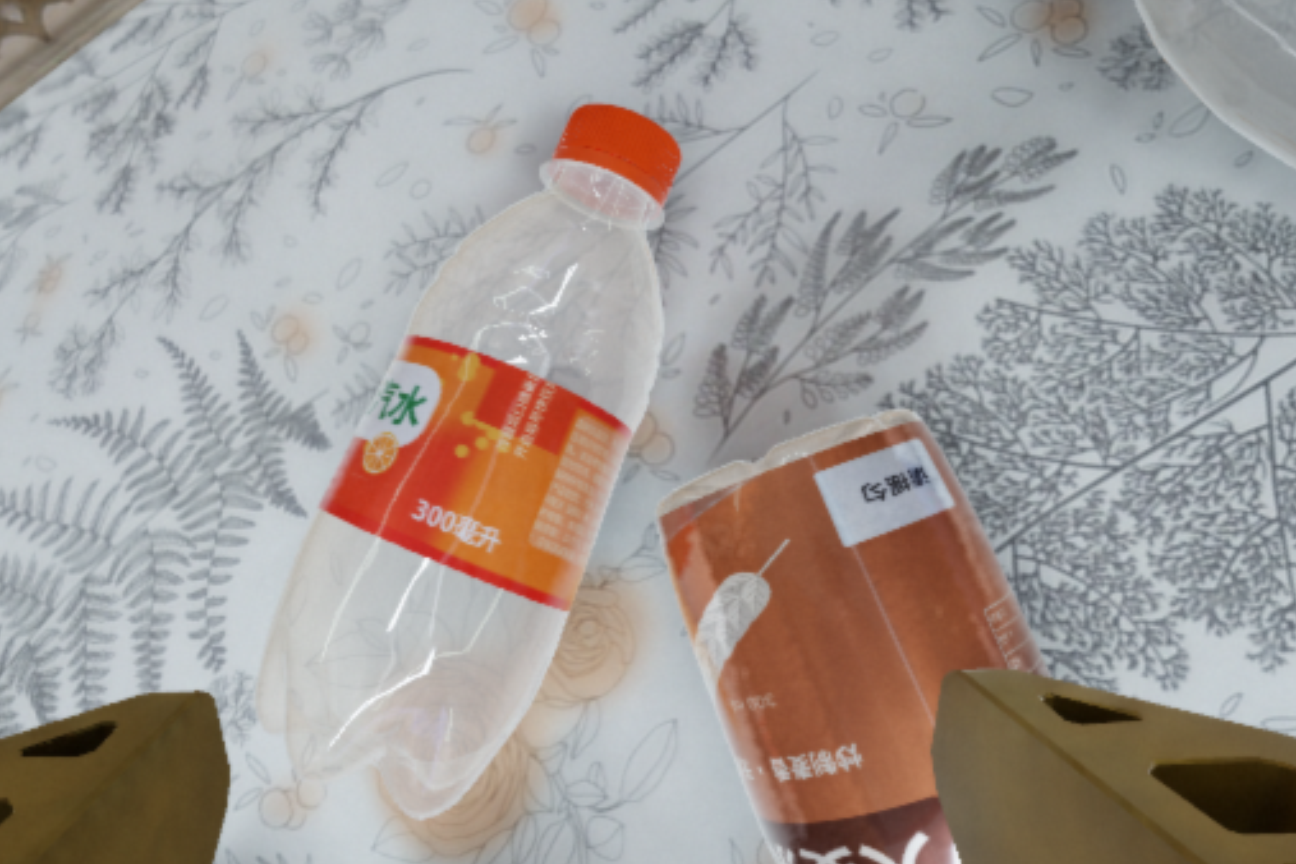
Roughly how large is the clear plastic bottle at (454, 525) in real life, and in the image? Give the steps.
Real span ≈ 13.6 cm
Endpoints: (361, 769), (599, 151)
Span in the image = √((599 - 361)² + (769 - 151)²) = 662 px
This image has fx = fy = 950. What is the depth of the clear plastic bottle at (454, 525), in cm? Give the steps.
Depth = focal length · real span / span in the image = 950 · 13.6 / 662 = 19.5 cm
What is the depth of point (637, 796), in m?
0.212
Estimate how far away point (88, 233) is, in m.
0.307
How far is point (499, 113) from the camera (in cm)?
27.4
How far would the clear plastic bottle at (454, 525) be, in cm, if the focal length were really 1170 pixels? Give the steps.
Depth = focal length · real span / span in the image = 1170 · 13.6 / 662 = 24.0 cm
